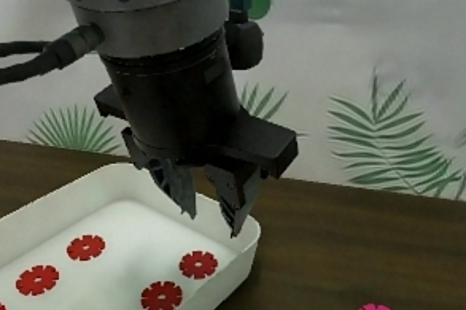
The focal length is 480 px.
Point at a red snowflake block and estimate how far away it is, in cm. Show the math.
Location: (29, 280)
Opposite edges: (16, 280), (55, 280)
Apparent span = 55 − 16 = 39 px
True span ≈ 3.1 cm
Distance = focal length × true span / apparent span = 480 × 3.1 / 39 = 38.2 cm
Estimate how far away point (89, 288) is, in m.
0.379
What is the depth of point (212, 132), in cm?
26.8
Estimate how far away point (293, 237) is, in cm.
43.9
